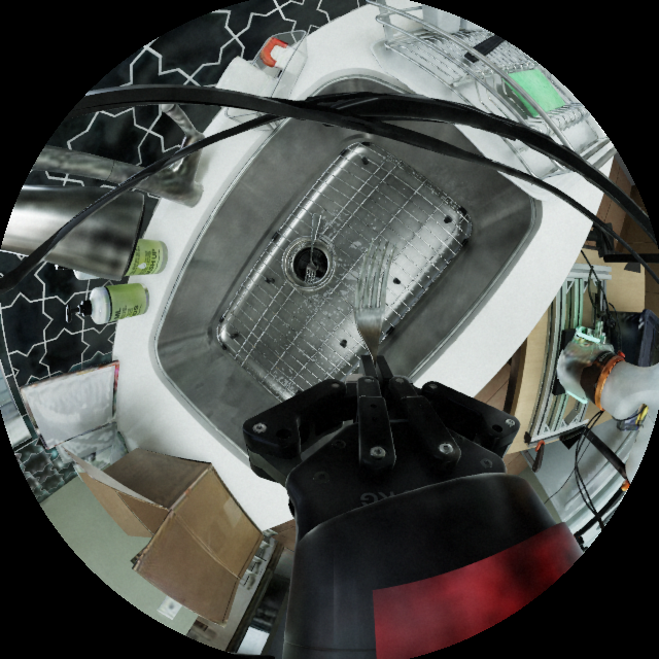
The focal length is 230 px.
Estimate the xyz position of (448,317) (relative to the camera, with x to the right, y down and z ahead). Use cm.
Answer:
(18.3, -1.8, 32.7)

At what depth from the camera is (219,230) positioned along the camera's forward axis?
1.209 ft

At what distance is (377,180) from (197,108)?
417mm

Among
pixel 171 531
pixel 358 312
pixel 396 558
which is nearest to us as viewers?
pixel 396 558

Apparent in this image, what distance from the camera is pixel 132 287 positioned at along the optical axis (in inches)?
12.94

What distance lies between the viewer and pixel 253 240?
0.480 m

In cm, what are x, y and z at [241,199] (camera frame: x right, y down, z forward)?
(-15.7, -23.3, 35.2)

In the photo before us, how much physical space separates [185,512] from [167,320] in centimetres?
40.3

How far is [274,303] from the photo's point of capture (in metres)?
0.583

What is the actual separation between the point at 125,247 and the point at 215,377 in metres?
0.525

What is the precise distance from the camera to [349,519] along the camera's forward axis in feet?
0.117

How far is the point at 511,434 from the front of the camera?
74 mm

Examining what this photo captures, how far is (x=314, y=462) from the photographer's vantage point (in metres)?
0.069

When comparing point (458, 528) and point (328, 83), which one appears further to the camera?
point (328, 83)

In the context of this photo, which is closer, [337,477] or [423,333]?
[337,477]

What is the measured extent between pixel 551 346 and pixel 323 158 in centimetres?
70.2

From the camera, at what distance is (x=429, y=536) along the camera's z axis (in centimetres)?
2.5
